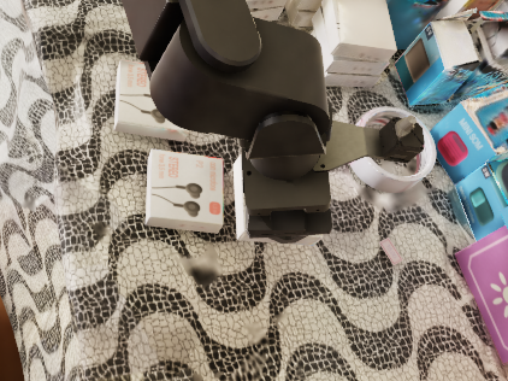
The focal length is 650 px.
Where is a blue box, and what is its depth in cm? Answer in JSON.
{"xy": [427, 56], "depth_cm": 75.7}
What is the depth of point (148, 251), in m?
0.62
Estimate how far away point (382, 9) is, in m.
0.75
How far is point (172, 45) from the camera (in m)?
0.39
